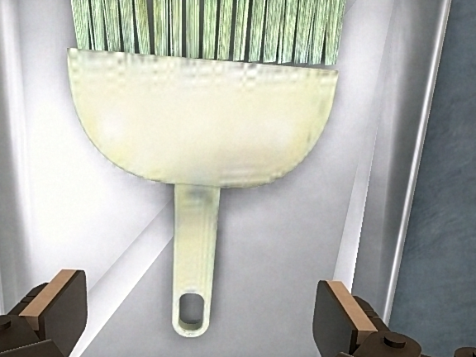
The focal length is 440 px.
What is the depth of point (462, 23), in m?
0.200
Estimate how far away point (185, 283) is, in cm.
22.5
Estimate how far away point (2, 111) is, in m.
0.199
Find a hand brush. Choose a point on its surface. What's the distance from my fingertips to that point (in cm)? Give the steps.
Where the fingertips would meet: pixel (201, 296), depth ≈ 15.4 cm
Hand brush: pixel (140, 118), depth ≈ 20.1 cm
Ahead = object depth - fingertip depth = 20.1 - 15.4 = 4.7 cm
Right of the fingertips ≈ -2.9 cm
Down from the fingertips ≈ -7.6 cm
Distance = sqrt(ahead^2 + right^2 + down^2) = sqrt(4.7^2 + (-2.9)^2 + (-7.6)^2) = 9.4 cm
